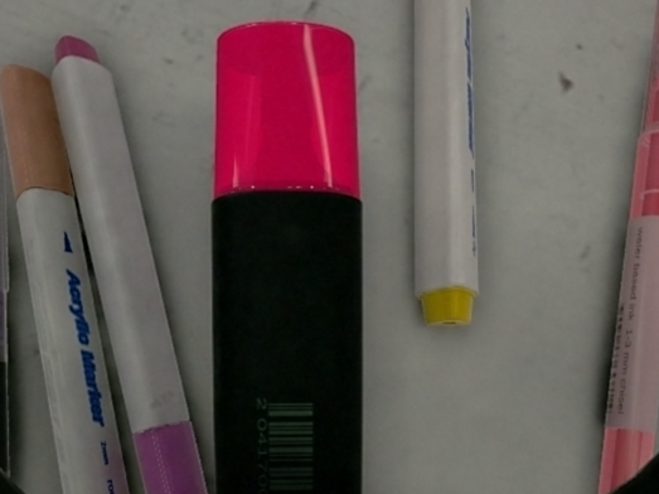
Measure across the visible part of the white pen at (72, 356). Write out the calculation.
Real span ≈ 1.3 cm
Opposite edges: (41, 362), (101, 352)
Apparent span = sqrt((101 - 41)^2 + (362 - 352)^2) = 61 px
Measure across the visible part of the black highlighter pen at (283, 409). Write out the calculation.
Real span ≈ 2.6 cm
Opposite edges: (213, 410), (363, 409)
Apparent span = sqrt((363 - 213)^2 + (410 - 409)^2) = 150 px
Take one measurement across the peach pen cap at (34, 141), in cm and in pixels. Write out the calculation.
Real span ≈ 3.0 cm
Opposite edges: (21, 65), (43, 189)
Apparent span = sqrt((43 - 21)^2 + (189 - 65)^2) = 126 px
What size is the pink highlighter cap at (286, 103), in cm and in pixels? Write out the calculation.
Real span ≈ 3.0 cm
Opposite edges: (286, 21), (286, 188)
Apparent span = 188 - 21 = 167 px
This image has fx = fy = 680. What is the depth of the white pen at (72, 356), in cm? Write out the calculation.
Distance = focal length * real span / apparent span = 680 * 1.3 / 61 = 14.5 cm
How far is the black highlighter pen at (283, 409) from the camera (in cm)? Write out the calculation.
Distance = focal length * real span / apparent span = 680 * 2.6 / 150 = 11.8 cm
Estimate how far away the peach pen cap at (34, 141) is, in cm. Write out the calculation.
Distance = focal length * real span / apparent span = 680 * 3.0 / 126 = 16.2 cm
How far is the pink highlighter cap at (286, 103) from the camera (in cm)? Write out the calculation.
Distance = focal length * real span / apparent span = 680 * 3.0 / 167 = 12.2 cm
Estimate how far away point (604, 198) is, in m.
0.163
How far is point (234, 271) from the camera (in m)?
0.116
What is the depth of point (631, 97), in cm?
16.6
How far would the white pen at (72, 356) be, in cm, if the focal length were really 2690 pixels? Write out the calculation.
Distance = focal length * real span / apparent span = 2690 * 1.3 / 61 = 57.3 cm
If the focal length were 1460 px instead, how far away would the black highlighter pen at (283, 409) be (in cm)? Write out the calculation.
Distance = focal length * real span / apparent span = 1460 * 2.6 / 150 = 25.3 cm
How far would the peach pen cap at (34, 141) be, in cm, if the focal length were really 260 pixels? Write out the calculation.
Distance = focal length * real span / apparent span = 260 * 3.0 / 126 = 6.2 cm
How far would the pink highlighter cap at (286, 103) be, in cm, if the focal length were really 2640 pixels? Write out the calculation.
Distance = focal length * real span / apparent span = 2640 * 3.0 / 167 = 47.4 cm
